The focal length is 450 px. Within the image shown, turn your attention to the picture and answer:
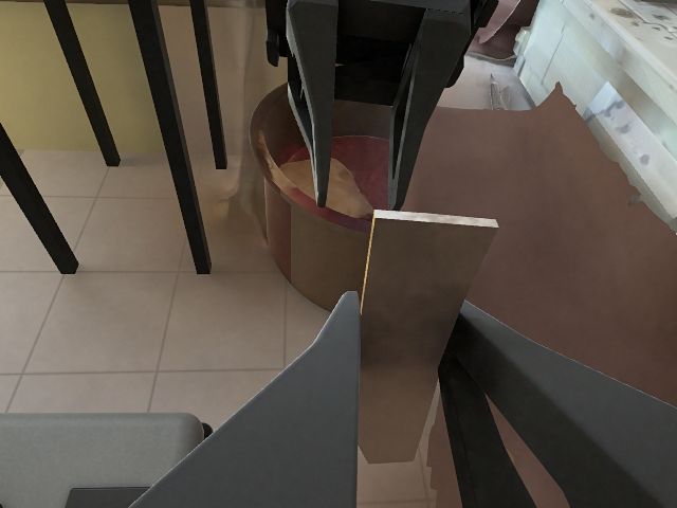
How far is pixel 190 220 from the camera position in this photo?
111.0cm

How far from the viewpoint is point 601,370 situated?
0.24 m

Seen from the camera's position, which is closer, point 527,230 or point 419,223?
point 419,223

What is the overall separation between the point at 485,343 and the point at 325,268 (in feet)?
3.37

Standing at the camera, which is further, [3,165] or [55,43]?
[55,43]

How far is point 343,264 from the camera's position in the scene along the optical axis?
1.06 m

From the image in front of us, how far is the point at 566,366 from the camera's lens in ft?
0.21

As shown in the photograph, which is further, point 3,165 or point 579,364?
point 3,165

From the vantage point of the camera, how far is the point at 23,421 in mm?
797

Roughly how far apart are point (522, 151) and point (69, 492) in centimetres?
82.5

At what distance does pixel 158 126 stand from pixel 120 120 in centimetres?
11.8

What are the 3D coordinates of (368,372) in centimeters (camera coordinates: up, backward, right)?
(-2.8, -10.7, 0.7)

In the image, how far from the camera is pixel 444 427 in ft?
0.78

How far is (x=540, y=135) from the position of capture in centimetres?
35.9

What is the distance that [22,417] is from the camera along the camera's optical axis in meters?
0.81

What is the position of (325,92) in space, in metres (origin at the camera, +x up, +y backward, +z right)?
(0.064, -0.181, -0.005)

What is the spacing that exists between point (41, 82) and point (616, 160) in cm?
159.1
